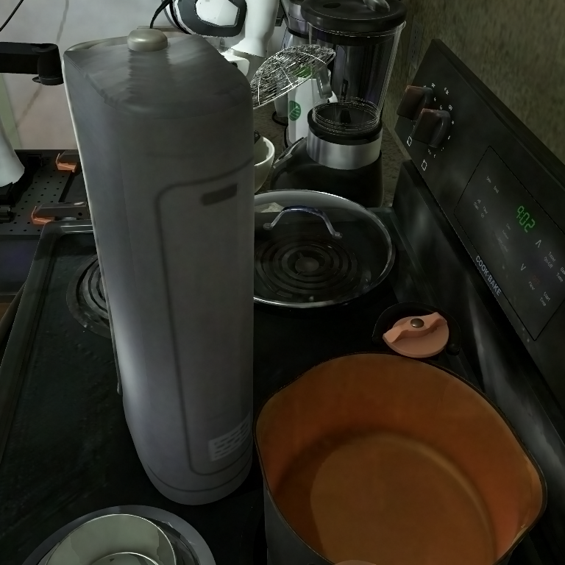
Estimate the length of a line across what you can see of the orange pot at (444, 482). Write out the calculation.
Real span ~ 23.0 cm
Edge pixels: (252, 433), (517, 433)
Apparent span = 517 - 252 = 265 px
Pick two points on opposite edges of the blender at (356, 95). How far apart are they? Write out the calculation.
Real span ~ 23.0 cm
Edge pixels: (356, 32), (356, 169)
Apparent span = 169 - 32 = 137 px
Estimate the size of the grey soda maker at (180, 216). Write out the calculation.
Real span ~ 43.1 cm
Edge pixels: (147, 28), (229, 494)
Apparent span = sqrt((229 - 147)**2 + (494 - 28)**2) = 473 px
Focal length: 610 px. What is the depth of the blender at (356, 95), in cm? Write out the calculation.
Distance = focal length * real span / apparent span = 610 * 23.0 / 137 = 102.4 cm
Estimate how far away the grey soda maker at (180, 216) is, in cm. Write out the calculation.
Distance = focal length * real span / apparent span = 610 * 43.1 / 473 = 55.6 cm
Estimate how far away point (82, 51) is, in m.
0.448
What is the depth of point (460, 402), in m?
0.581
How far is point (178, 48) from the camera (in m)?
0.460
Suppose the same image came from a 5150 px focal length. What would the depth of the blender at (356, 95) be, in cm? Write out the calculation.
Distance = focal length * real span / apparent span = 5150 * 23.0 / 137 = 864.6 cm
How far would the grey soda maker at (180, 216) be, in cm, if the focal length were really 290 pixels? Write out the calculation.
Distance = focal length * real span / apparent span = 290 * 43.1 / 473 = 26.4 cm
